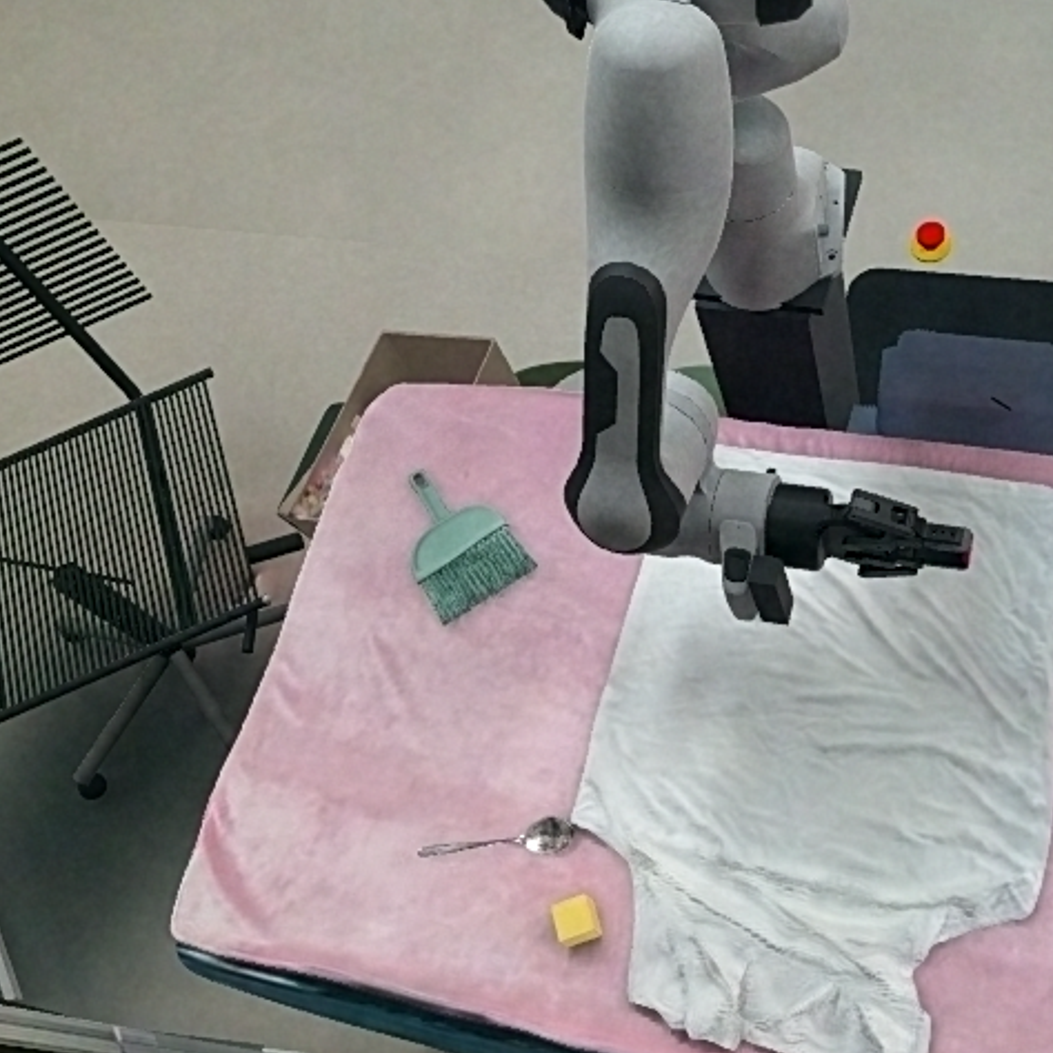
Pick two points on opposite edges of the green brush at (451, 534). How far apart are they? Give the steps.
Physical size ~ 11.0 cm
Edges: (411, 560), (495, 508)
Size in the image = sqrt((495 - 411)**2 + (560 - 508)**2) = 99 px
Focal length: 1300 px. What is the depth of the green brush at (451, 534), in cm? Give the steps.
Depth = focal length * physical size / size in the image = 1300 * 11.0 / 99 = 144.4 cm
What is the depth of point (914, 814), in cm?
123.6
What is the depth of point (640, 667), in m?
1.354
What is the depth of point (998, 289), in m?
2.127
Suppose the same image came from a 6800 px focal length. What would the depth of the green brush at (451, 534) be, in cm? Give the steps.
Depth = focal length * physical size / size in the image = 6800 * 11.0 / 99 = 755.6 cm
